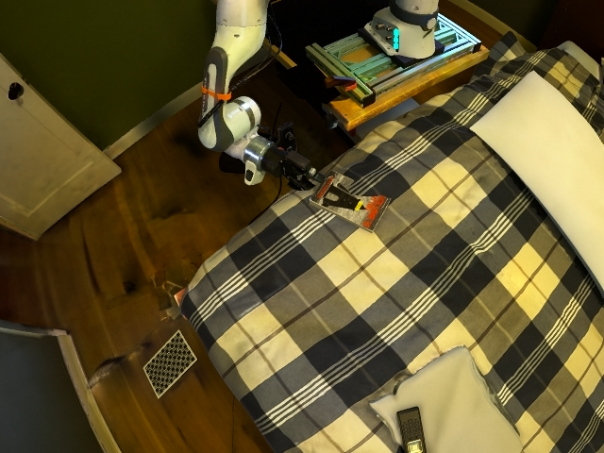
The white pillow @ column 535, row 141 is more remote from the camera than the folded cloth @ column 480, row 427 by 14.3 centimeters.
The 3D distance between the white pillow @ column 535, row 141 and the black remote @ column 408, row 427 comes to 78.3 centimeters.
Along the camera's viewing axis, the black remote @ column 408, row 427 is 54.9 centimeters out.
